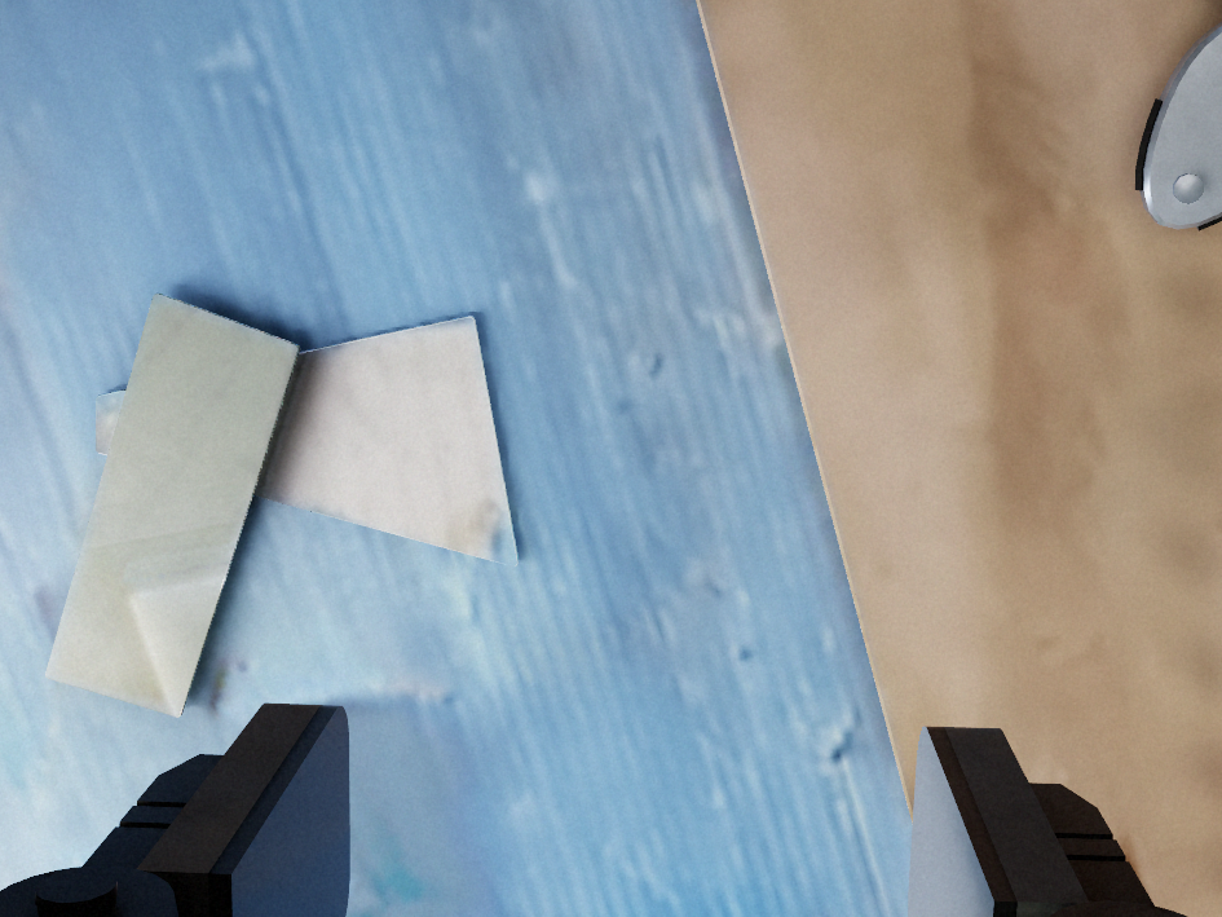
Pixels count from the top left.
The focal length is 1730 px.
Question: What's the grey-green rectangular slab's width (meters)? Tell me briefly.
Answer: A gripper closing on the grey-green rectangular slab needs an opening of about 0.025 m.

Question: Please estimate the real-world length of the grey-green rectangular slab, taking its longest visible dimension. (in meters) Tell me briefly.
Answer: The actual length of the grey-green rectangular slab is close to 0.070 m.

